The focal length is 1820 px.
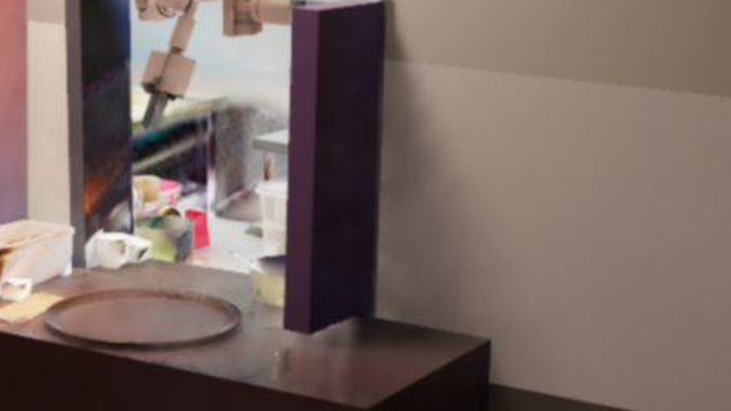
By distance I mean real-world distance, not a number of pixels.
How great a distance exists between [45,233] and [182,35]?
2.350ft

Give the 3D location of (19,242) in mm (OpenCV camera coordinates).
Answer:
(-754, 82, 3968)

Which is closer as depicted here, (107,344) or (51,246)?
(107,344)

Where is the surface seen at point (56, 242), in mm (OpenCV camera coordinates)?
(-696, 84, 4096)

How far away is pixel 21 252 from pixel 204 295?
41.6 centimetres

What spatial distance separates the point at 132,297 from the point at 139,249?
302 millimetres

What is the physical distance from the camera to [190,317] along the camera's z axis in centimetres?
382.2

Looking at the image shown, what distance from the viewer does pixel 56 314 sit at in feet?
12.459

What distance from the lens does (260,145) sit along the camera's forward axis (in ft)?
19.744

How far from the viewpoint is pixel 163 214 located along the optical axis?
452.6 cm

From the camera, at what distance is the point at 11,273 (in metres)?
3.969

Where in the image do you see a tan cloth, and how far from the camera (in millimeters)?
(23, 306), 3849 millimeters

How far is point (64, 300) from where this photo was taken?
387.2 cm

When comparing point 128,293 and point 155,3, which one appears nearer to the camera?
point 128,293

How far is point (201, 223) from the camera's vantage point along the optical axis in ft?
15.063

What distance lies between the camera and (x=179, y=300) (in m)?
3.952

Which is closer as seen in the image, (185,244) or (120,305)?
(120,305)

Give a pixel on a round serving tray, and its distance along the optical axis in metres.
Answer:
(109, 319), 3.789 metres

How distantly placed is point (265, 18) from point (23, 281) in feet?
4.516
